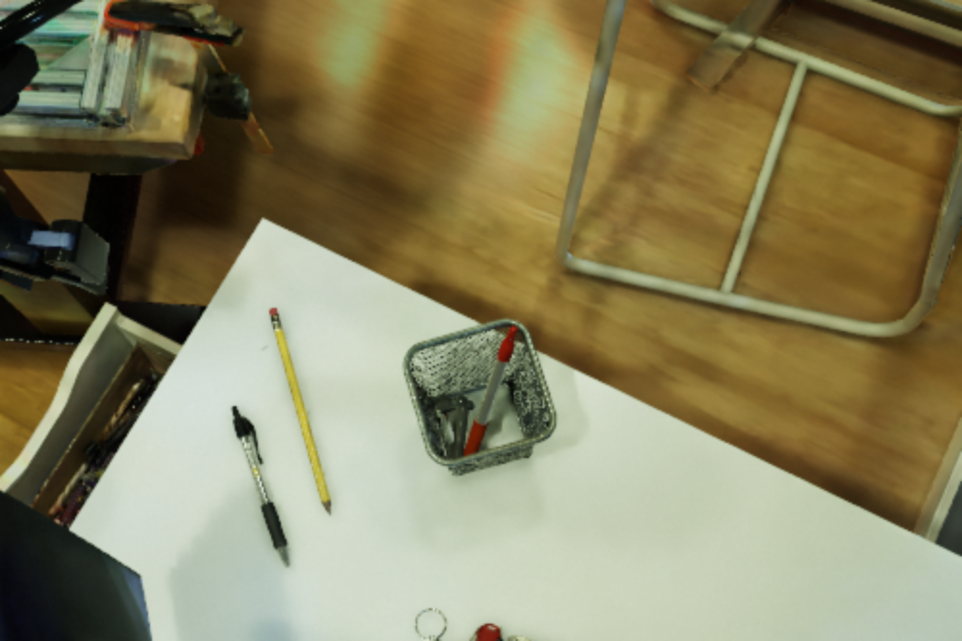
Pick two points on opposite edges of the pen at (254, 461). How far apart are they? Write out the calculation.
Actual size ≈ 13.6 cm
Edge pixels: (232, 402), (288, 553)
Apparent size = √((288 − 232)² + (553 − 402)²) = 161 px
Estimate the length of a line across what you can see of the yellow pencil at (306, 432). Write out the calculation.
Actual size ≈ 18.8 cm
Edge pixels: (271, 308), (330, 515)
Apparent size = √((330 − 271)² + (515 − 308)²) = 215 px
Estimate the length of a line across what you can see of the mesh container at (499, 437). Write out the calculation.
Actual size ≈ 9.8 cm
Edge pixels: (415, 415), (544, 379)
Apparent size = √((544 − 415)² + (415 − 379)²) = 134 px
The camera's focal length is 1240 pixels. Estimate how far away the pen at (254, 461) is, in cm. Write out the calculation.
Depth = focal length × actual size ÷ apparent size = 1240 × 13.6 ÷ 161 = 104.7 cm
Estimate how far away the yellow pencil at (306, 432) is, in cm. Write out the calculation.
Depth = focal length × actual size ÷ apparent size = 1240 × 18.8 ÷ 215 = 108.4 cm
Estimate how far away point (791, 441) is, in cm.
171.8
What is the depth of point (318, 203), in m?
1.925
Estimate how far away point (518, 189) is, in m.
1.892
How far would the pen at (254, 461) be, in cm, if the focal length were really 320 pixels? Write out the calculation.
Depth = focal length × actual size ÷ apparent size = 320 × 13.6 ÷ 161 = 27.0 cm
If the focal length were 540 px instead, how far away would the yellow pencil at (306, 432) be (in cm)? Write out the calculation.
Depth = focal length × actual size ÷ apparent size = 540 × 18.8 ÷ 215 = 47.2 cm
